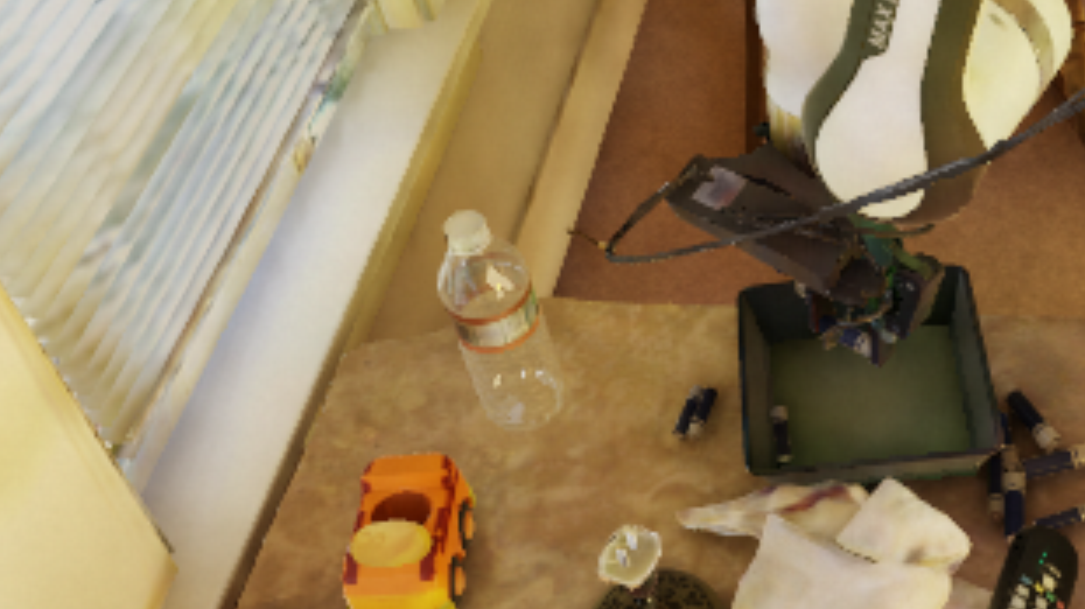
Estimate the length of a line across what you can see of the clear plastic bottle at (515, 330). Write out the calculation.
Physical size: about 6.2 cm
Endpoints: (462, 349), (545, 320)
Apparent size = sqrt((545 - 462)^2 + (349 - 320)^2) = 88 px
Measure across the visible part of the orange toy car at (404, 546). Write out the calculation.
Physical size: about 8.0 cm
Endpoints: (350, 538), (464, 555)
Apparent size = sqrt((464 - 350)^2 + (555 - 538)^2) = 115 px
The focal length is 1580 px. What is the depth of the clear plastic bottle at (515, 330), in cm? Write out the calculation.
Distance = focal length * physical size / apparent size = 1580 * 6.2 / 88 = 111.3 cm
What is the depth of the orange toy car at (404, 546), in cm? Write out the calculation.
Distance = focal length * physical size / apparent size = 1580 * 8.0 / 115 = 109.9 cm
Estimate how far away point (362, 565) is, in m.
1.041
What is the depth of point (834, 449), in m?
1.115
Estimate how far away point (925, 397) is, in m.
1.137
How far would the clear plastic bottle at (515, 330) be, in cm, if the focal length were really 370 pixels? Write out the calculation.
Distance = focal length * physical size / apparent size = 370 * 6.2 / 88 = 26.1 cm
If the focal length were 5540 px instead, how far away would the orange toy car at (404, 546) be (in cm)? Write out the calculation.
Distance = focal length * physical size / apparent size = 5540 * 8.0 / 115 = 385.4 cm
